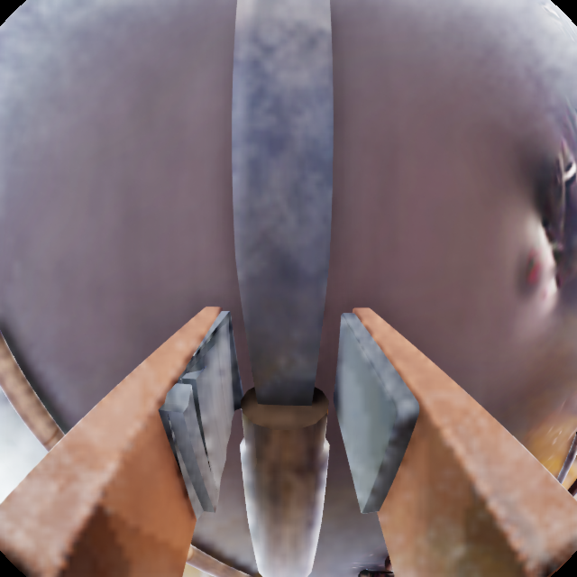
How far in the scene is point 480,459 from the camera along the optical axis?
1.6 cm

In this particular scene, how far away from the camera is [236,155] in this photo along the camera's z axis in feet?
0.163

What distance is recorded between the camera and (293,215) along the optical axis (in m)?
0.052

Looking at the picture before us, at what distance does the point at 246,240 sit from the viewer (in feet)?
0.175

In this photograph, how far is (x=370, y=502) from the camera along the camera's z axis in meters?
0.032

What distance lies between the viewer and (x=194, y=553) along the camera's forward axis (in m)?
0.143

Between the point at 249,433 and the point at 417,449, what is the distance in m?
0.042

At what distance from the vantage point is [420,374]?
0.032m

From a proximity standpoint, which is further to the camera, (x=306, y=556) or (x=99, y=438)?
(x=306, y=556)

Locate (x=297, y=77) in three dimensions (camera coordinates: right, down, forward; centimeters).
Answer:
(0.2, -4.5, 4.6)

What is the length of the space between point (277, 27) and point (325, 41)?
0.041 ft

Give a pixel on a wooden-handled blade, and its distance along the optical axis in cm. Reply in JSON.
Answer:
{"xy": [287, 299], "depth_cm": 5.5}

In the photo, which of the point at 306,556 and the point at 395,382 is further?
the point at 306,556

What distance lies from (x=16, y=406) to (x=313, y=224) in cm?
19.5

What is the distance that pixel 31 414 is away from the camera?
0.097 m

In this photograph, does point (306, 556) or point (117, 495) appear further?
point (306, 556)

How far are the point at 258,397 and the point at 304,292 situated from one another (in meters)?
0.028

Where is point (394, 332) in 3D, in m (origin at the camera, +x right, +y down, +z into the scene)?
(0.020, 0.008, 0.047)
